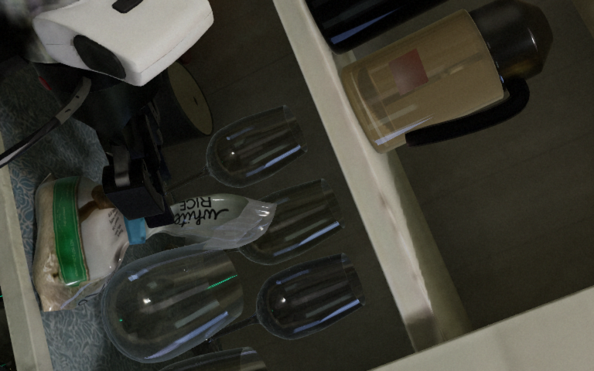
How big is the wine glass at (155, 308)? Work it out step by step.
Real size ≈ 12.7 cm
Edge pixels: (106, 331), (236, 271)
Size in pixels = sqrt((236 - 106)^2 + (331 - 271)^2) = 143 px
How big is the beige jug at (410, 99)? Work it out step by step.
Real size ≈ 10.0 cm
Edge pixels: (360, 125), (492, 60)
Size in pixels = sqrt((492 - 360)^2 + (125 - 60)^2) = 147 px
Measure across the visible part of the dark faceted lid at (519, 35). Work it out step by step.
Real size ≈ 4.9 cm
Edge pixels: (488, 50), (549, 23)
Size in pixels = sqrt((549 - 488)^2 + (50 - 23)^2) = 67 px
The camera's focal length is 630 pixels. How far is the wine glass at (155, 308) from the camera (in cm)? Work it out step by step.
Depth = focal length * real size / size in pixels = 630 * 12.7 / 143 = 56.0 cm
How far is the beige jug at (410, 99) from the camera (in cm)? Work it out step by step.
Depth = focal length * real size / size in pixels = 630 * 10.0 / 147 = 42.9 cm
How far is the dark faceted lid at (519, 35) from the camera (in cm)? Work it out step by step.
Depth = focal length * real size / size in pixels = 630 * 4.9 / 67 = 46.1 cm
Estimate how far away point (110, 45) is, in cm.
32.4
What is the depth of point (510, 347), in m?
0.350
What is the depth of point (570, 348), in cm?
34.0
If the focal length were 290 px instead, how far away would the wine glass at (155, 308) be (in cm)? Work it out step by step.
Depth = focal length * real size / size in pixels = 290 * 12.7 / 143 = 25.8 cm
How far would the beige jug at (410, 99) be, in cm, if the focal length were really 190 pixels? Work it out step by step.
Depth = focal length * real size / size in pixels = 190 * 10.0 / 147 = 12.9 cm
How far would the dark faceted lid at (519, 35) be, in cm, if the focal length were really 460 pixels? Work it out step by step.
Depth = focal length * real size / size in pixels = 460 * 4.9 / 67 = 33.6 cm
